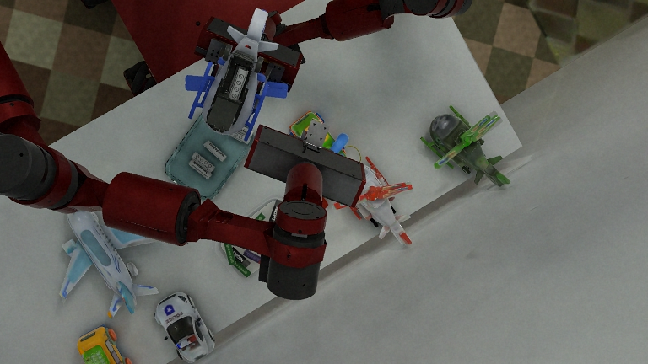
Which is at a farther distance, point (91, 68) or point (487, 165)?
point (91, 68)

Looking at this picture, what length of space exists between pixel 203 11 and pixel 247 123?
0.95m

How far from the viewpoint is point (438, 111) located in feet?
4.68

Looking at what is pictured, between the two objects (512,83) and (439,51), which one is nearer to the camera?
(439,51)

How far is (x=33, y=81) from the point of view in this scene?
2.15 metres

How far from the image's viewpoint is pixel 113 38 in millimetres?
2167

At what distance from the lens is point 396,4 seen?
43.84 inches

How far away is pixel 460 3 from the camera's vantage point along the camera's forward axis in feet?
3.73

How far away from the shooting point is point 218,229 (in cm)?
80.5

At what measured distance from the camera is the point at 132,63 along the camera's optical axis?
7.147 feet

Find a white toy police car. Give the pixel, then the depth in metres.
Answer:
(189, 322), 1.343 metres

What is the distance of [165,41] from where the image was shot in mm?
1855

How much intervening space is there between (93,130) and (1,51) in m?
0.52

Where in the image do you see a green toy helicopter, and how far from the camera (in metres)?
(461, 143), 1.324 metres

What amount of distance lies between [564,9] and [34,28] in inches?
67.66

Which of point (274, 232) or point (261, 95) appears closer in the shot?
point (274, 232)

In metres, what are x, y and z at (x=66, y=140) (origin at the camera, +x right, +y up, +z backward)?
(-0.500, 0.081, -1.343)

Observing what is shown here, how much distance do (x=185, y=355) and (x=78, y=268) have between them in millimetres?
263

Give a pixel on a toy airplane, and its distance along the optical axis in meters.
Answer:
(89,250), 1.302 meters

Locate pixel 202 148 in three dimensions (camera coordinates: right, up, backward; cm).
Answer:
(-24.0, 6.6, -137.4)
